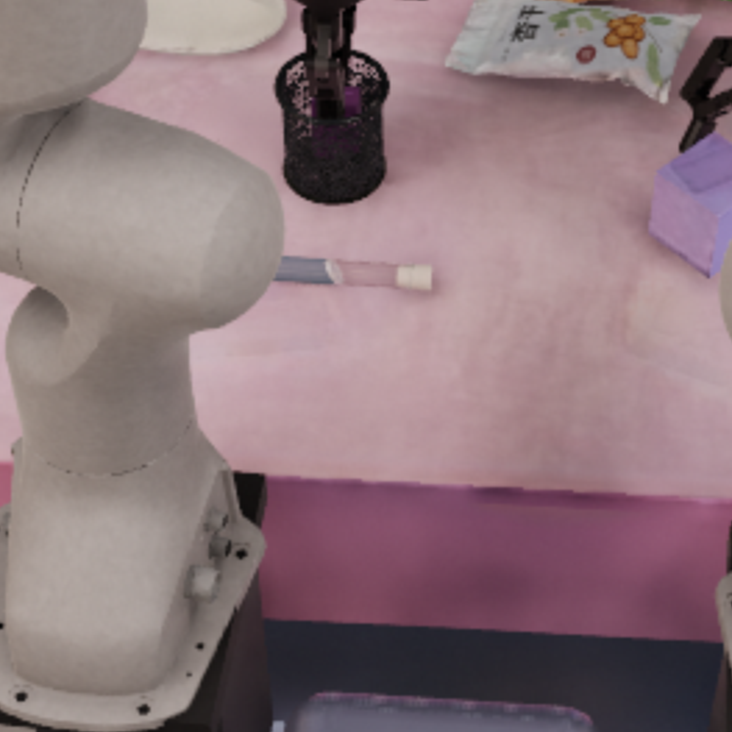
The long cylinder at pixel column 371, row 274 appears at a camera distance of 1.6 m.
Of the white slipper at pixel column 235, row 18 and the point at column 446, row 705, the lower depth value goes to the point at column 446, row 705.
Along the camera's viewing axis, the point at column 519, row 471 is 1.5 m out.
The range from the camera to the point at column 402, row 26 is 1.8 m.
